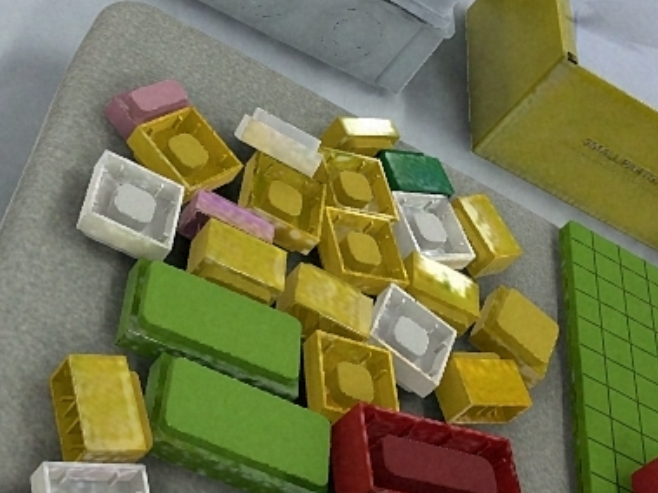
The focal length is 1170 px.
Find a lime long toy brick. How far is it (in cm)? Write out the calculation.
Position in the image: (261, 460)
Endpoints: (219, 482), (255, 387)
Apparent span = √((255 − 219)² + (482 − 387)²) = 102 px
Actual span ≈ 3.2 cm
Distance = focal length × actual span ÷ apparent span = 1170 × 3.2 ÷ 102 = 36.7 cm
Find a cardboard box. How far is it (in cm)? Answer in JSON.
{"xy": [573, 82], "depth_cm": 61.5}
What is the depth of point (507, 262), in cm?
50.5
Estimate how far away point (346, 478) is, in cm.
38.1
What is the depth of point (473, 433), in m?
0.406
